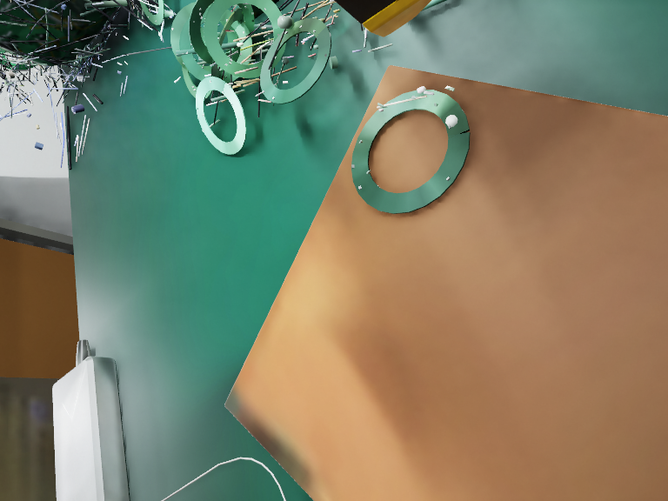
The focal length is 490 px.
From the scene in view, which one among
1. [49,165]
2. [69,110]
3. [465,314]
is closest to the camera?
[465,314]

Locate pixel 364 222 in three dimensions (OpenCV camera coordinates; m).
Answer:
(0.016, -0.015, 0.262)

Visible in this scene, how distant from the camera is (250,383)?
28.2cm

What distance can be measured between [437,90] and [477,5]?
118mm

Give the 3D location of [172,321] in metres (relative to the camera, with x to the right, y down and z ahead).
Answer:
(-0.145, 0.064, 0.440)

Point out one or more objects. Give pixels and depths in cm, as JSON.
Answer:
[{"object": "flat green ring", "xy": [364, 141], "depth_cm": 27.1}]

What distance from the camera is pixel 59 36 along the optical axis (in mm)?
592

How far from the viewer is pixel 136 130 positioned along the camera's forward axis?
56.1 centimetres

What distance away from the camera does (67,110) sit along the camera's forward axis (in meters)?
0.676

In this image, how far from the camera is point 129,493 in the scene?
417 millimetres

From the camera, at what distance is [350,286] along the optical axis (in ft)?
0.843

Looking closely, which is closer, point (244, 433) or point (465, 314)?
point (465, 314)

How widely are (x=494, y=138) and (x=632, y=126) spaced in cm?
5.5

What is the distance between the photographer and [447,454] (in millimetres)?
208

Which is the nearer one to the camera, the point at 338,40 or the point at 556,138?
the point at 556,138

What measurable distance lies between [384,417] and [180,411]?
24.0cm

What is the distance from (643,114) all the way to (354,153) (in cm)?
13.6

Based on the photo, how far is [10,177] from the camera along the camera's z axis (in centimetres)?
149.7
